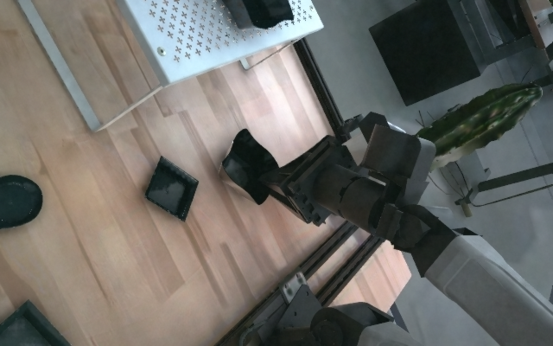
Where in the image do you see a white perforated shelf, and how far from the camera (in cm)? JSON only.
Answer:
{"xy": [164, 49], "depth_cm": 46.4}

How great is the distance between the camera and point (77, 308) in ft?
1.612

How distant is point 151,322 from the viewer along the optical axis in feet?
1.790

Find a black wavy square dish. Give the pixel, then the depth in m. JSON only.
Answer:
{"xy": [244, 162], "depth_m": 0.725}

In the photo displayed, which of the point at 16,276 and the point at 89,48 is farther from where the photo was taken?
the point at 89,48

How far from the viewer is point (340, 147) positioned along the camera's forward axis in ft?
2.042

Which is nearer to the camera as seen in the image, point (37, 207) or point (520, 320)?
point (520, 320)

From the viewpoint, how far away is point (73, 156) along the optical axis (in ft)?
1.751

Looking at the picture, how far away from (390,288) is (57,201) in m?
0.629

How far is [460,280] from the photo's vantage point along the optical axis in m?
0.463

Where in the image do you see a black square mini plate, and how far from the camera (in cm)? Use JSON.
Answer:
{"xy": [173, 188], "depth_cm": 61.4}

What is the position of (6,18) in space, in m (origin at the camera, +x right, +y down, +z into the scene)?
(-0.289, -0.165, 0.523)

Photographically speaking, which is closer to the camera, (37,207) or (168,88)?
(37,207)

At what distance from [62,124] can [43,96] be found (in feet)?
0.117

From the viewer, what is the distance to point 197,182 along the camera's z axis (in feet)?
2.065

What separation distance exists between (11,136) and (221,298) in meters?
0.309

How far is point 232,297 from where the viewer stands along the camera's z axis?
638mm

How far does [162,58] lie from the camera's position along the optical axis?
46.0 centimetres

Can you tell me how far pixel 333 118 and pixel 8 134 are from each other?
1.882ft

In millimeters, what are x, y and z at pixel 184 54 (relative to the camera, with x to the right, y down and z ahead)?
(-91, -117, 482)
